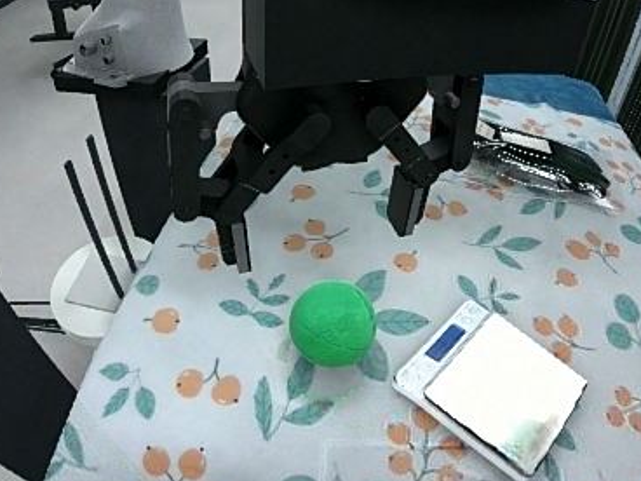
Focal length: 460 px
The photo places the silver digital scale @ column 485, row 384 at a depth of 12.0 in.
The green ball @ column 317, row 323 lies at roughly 11.6 in from the camera.
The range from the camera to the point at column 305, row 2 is 3.2 in.
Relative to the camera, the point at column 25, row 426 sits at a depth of 16.6 in.
